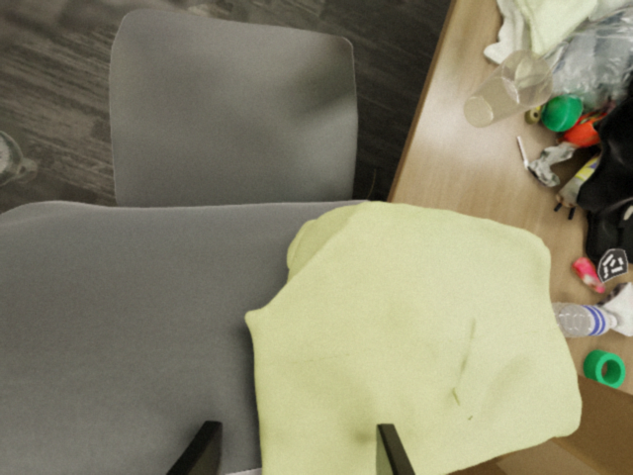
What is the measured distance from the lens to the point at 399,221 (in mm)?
158

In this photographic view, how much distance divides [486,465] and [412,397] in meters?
0.29

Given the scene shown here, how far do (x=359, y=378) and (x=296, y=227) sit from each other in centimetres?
17.6

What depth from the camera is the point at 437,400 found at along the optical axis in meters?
0.14

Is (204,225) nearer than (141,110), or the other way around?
(204,225)

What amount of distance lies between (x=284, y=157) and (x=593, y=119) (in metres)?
0.58

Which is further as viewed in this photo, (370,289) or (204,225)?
(204,225)

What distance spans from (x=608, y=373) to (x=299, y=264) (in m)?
0.71

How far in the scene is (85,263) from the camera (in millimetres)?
205

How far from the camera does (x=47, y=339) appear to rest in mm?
144

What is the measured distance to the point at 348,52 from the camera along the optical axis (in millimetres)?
665

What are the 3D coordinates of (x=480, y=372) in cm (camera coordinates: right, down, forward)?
(7.9, 6.5, 14.3)

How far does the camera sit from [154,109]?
1.918 feet

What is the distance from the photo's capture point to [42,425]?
117 mm

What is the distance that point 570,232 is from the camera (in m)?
0.56

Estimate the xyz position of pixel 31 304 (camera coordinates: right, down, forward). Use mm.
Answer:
(-157, 37, 164)

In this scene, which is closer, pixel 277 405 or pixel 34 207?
pixel 277 405
